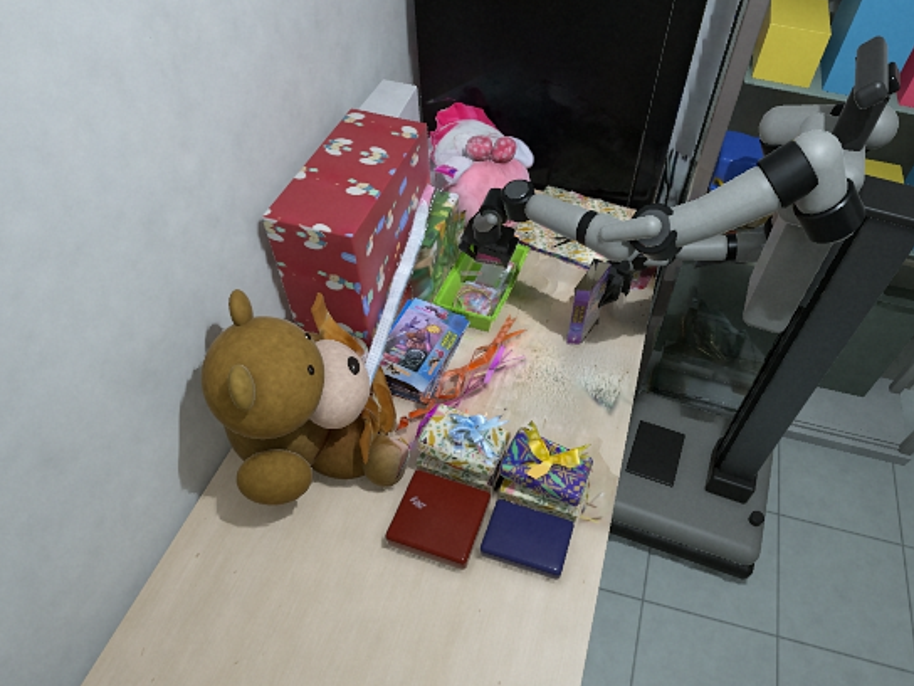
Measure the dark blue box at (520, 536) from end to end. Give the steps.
Actual size ≈ 14.7 cm
Opposite edges: (487, 526), (567, 551)
Size in the image = √((567 − 487)² + (551 − 526)²) = 84 px
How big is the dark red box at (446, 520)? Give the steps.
Actual size ≈ 15.2 cm
Opposite edges: (398, 505), (478, 531)
Size in the image = √((478 − 398)² + (531 − 505)²) = 84 px
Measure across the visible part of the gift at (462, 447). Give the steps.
Actual size ≈ 9.6 cm
Opposite edges: (457, 466), (471, 415)
Size in the image = √((471 − 457)² + (466 − 415)²) = 53 px
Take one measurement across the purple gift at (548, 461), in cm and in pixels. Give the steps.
Actual size ≈ 15.2 cm
Opposite edges: (509, 446), (587, 477)
Size in the image = √((587 − 509)² + (477 − 446)²) = 84 px
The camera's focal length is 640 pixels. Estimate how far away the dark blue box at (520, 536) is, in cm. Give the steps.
Distance from the camera = focal length × actual size ÷ size in the image = 640 × 14.7 ÷ 84 = 112.0 cm
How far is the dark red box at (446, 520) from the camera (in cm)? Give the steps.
Distance from the camera = focal length × actual size ÷ size in the image = 640 × 15.2 ÷ 84 = 115.8 cm
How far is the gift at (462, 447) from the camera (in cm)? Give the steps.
Distance from the camera = focal length × actual size ÷ size in the image = 640 × 9.6 ÷ 53 = 115.9 cm
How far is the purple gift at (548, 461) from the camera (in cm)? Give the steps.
Distance from the camera = focal length × actual size ÷ size in the image = 640 × 15.2 ÷ 84 = 115.8 cm
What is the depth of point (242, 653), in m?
1.010
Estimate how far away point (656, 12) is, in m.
1.387
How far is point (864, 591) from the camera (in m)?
1.974
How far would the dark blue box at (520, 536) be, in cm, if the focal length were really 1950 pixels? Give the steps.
Distance from the camera = focal length × actual size ÷ size in the image = 1950 × 14.7 ÷ 84 = 341.2 cm
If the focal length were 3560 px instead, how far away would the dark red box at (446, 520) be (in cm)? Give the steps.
Distance from the camera = focal length × actual size ÷ size in the image = 3560 × 15.2 ÷ 84 = 644.2 cm
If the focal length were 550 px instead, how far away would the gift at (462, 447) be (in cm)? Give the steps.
Distance from the camera = focal length × actual size ÷ size in the image = 550 × 9.6 ÷ 53 = 99.6 cm
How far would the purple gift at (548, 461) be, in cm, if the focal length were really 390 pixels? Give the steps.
Distance from the camera = focal length × actual size ÷ size in the image = 390 × 15.2 ÷ 84 = 70.6 cm
